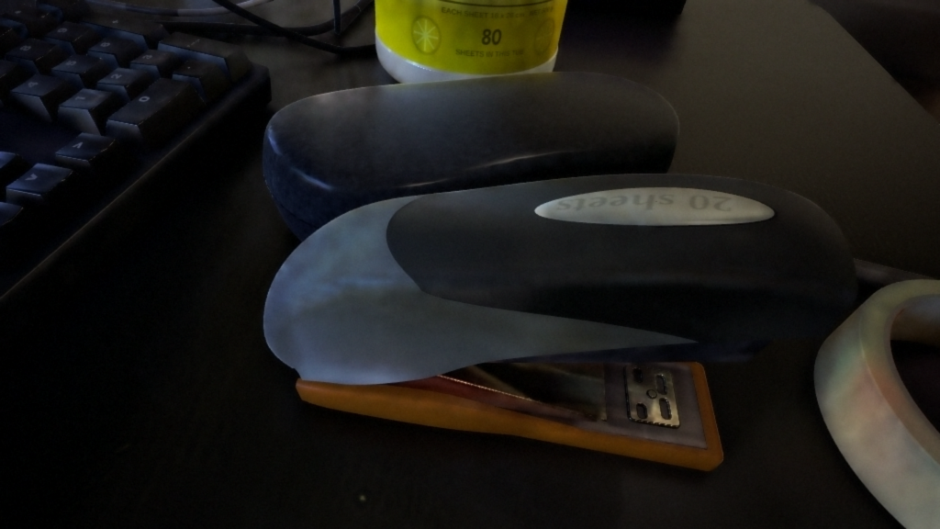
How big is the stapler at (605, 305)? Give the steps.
Actual size ≈ 11.0 cm
Edges: (290, 254), (802, 337)
Size in the image = sqrt((802 - 290)^2 + (337 - 254)^2) = 519 px
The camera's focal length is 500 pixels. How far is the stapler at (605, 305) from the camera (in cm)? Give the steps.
Depth = focal length * actual size / size in the image = 500 * 11.0 / 519 = 10.6 cm
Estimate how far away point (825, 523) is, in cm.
13.5
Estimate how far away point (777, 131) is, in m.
0.28
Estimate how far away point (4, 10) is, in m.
0.23
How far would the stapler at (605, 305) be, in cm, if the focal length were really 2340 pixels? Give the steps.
Depth = focal length * actual size / size in the image = 2340 * 11.0 / 519 = 49.6 cm
